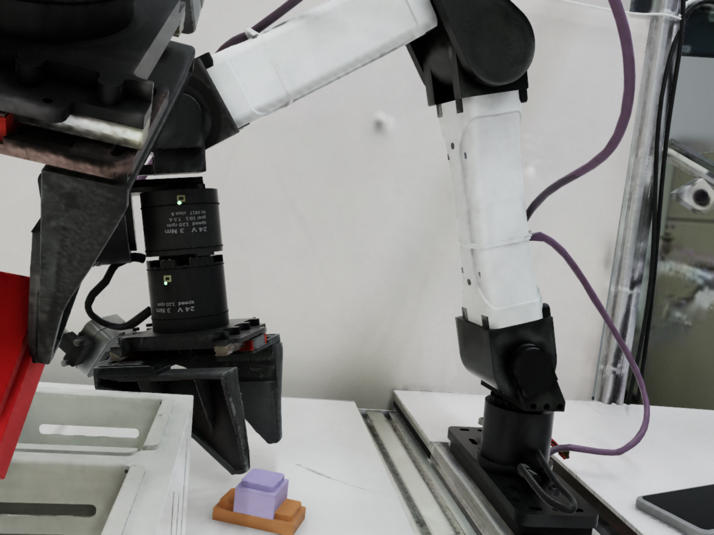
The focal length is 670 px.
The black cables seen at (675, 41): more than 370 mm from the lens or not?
yes

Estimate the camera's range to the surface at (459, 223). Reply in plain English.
The camera is 580 mm from the surface at (459, 223).

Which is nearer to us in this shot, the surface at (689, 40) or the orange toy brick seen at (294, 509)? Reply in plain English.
The orange toy brick seen at (294, 509) is closer to the camera.

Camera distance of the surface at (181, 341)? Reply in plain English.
474 mm from the camera.

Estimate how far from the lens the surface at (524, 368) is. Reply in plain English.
Roughly 557 mm from the viewpoint.

